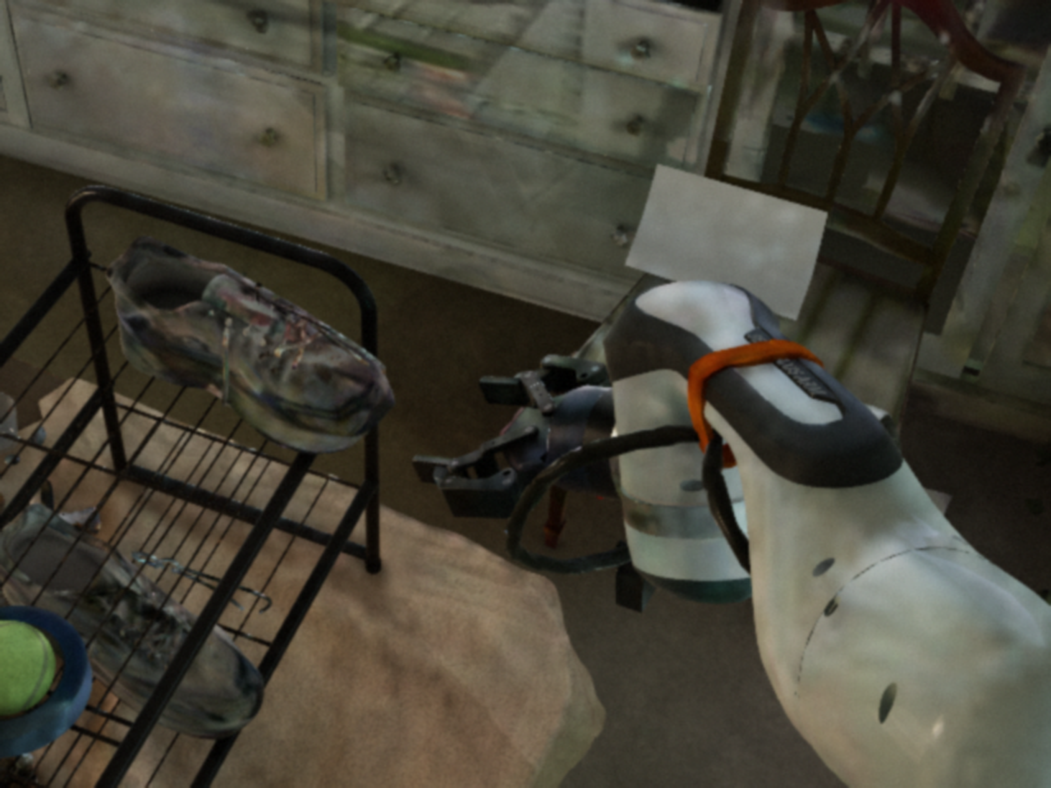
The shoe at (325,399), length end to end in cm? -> 25 centimetres.
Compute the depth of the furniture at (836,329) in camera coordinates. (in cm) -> About 228 centimetres.
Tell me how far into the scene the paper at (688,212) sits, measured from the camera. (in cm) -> Somewhere near 241 centimetres.
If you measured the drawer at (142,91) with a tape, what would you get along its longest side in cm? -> close to 64 centimetres
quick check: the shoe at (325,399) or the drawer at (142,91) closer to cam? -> Going with the shoe.
